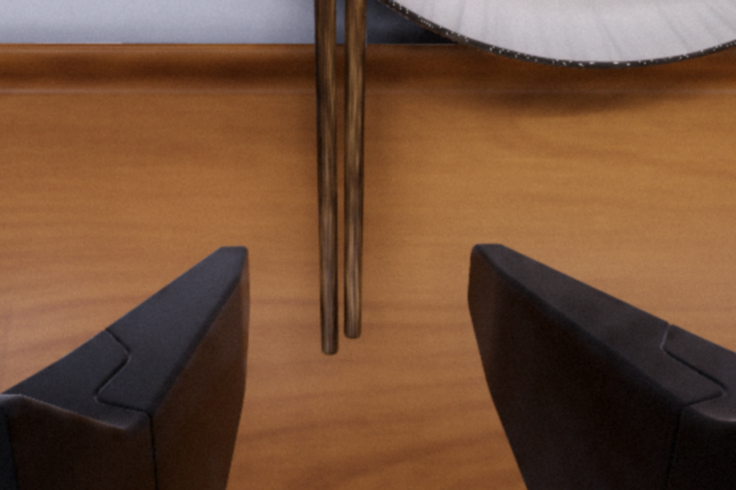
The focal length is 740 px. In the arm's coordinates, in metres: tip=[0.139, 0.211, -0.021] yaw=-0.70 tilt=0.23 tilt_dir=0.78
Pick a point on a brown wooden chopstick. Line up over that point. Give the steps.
Brown wooden chopstick: at (355, 125)
Spot straight below the gripper: (335, 221)
Error right in the image ~ 0.005 m
Error up in the image ~ 0.021 m
Image right, in the arm's axes = (cos(yaw), sin(yaw)) = (cos(-0.70), sin(-0.70)) = (0.765, -0.644)
Image up, in the arm's axes = (-sin(yaw), cos(yaw)) = (0.644, 0.765)
Move = error right * image right + error up * image up = 0.005 * (0.765, -0.644) + 0.021 * (0.644, 0.765) = (0.017, 0.013) m
New position = tip + move = (0.139, 0.211) + (0.017, 0.013) = (0.156, 0.224) m
Length of the move = sqrt(0.017**2 + 0.013**2) = 0.021 m
Lined up already (within 0.02 m)? 0.021 >= 0.02, so no
